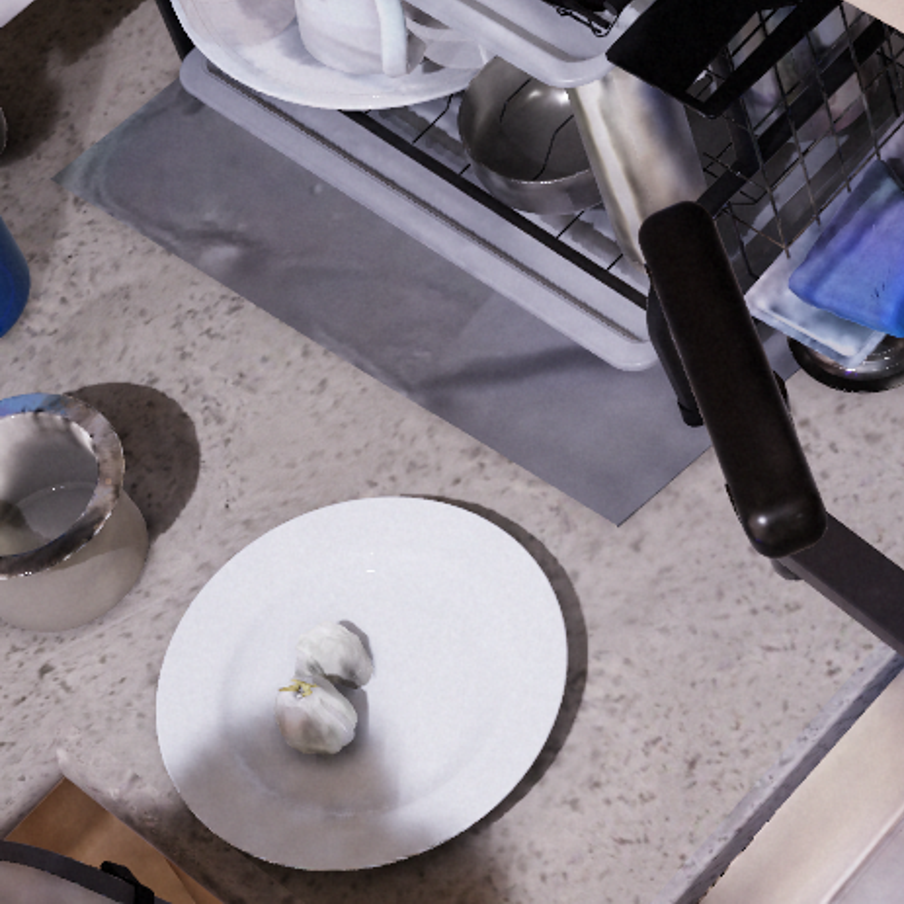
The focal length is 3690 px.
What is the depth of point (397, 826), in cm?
188.1
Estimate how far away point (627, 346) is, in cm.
198.1
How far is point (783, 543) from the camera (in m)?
1.406
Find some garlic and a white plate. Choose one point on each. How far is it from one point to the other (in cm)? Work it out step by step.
Garlic: pixel (319, 719), depth ≈ 190.2 cm
White plate: pixel (227, 758), depth ≈ 192.3 cm
Difference across the image ≈ 5.5 cm
Depth difference = 192.3 - 190.2 = 2.1 cm
Total distance = sqrt(difference across the image^2 + depth difference^2) = sqrt(5.5^2 + 2.1^2) = 5.9 cm
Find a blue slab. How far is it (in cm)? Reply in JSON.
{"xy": [873, 223], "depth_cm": 194.7}
